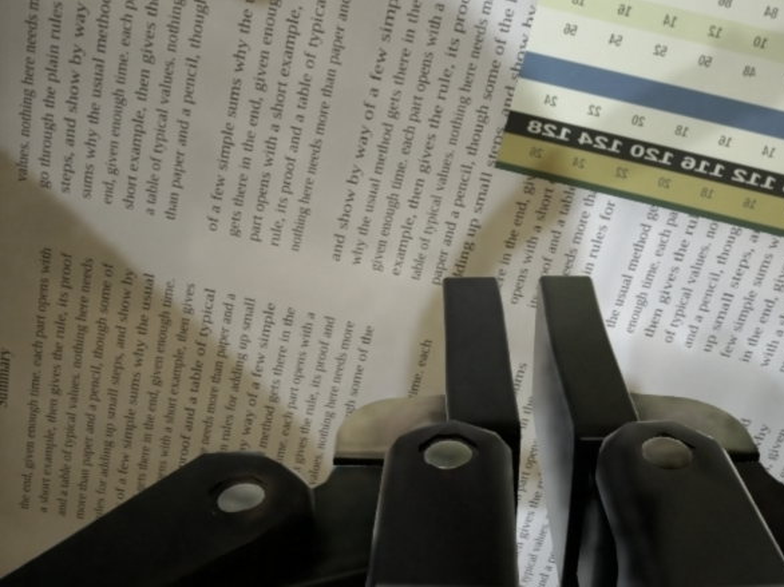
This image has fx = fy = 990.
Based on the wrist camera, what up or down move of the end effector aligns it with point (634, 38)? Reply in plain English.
About 2.8 centimetres up.

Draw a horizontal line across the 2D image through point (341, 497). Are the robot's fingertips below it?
No.

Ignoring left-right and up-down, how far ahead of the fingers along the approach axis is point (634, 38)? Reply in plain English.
Close to 6.2 centimetres.

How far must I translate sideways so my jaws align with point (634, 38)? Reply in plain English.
Roughly 2.6 centimetres to the right for point (634, 38).

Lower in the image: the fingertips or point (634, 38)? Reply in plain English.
In the image, the fingertips appear lower than point (634, 38).

